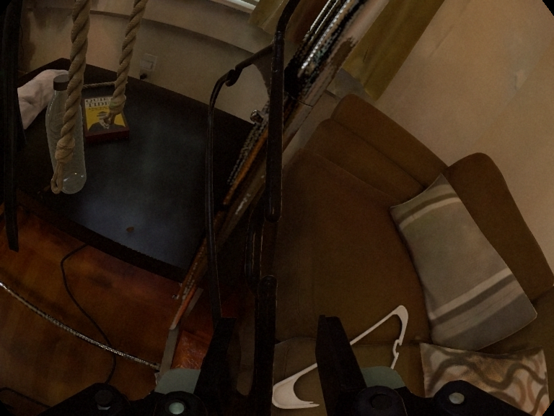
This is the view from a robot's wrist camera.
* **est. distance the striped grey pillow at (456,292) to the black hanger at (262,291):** 68 cm
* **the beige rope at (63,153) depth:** 12 cm
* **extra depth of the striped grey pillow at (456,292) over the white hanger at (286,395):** 22 cm
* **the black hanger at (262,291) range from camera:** 8 cm
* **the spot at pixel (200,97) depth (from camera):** 103 cm
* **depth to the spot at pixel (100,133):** 37 cm
